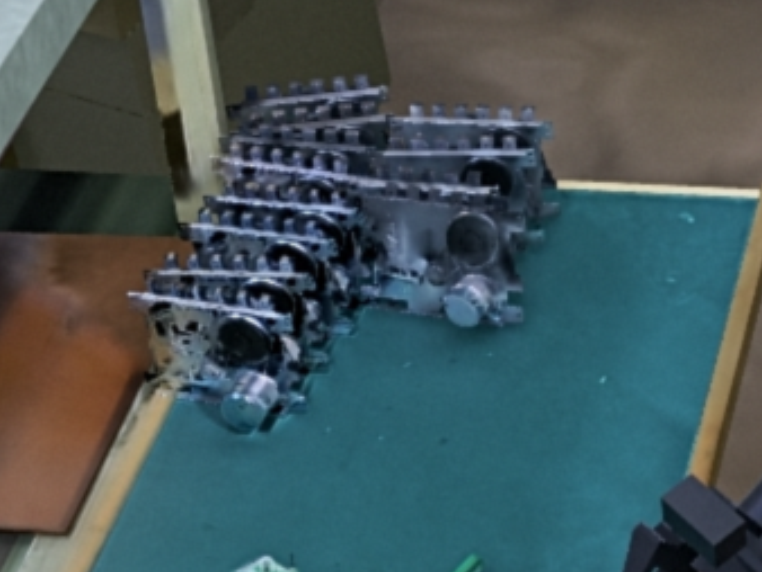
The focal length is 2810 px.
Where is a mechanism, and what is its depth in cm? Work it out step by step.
Pixel: (231, 359)
Opposite edges: (204, 286), (234, 427)
Apparent span = √((234 − 204)² + (427 − 286)²) = 144 px
Actual span ≈ 10.0 cm
Distance = focal length × actual span ÷ apparent span = 2810 × 10.0 ÷ 144 = 195.1 cm
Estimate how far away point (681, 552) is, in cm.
158.4
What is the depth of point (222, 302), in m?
1.935
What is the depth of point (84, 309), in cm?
208.8
